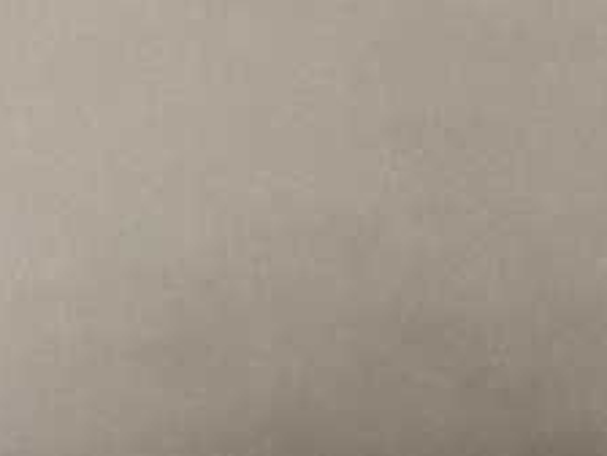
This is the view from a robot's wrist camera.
Guess how far the spot at column 432, row 196 is from the lens.
The camera is 6.4 inches from the spot at column 432, row 196.
Estimate the distance from the camera to the spot at column 434, row 194.
About 6.4 inches.
how far is it the spot at column 245, row 88 to the spot at column 456, row 120
It's about 0.8 inches.
